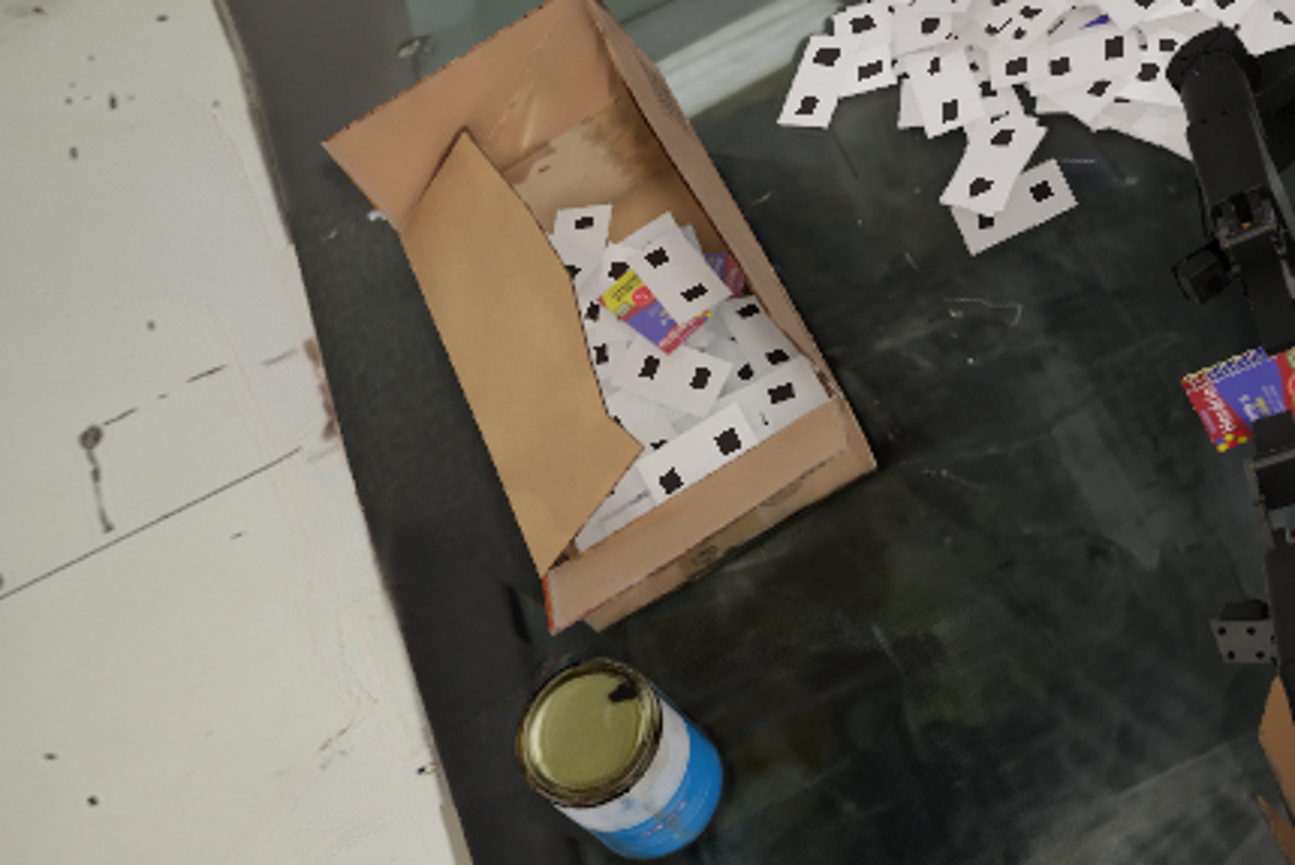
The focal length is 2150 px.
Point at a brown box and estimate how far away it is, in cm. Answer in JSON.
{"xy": [429, 173], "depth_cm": 172.0}
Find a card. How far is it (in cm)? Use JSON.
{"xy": [585, 224], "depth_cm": 178.1}
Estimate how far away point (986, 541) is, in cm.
157.0
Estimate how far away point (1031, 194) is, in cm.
169.4
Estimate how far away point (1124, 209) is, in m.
1.661
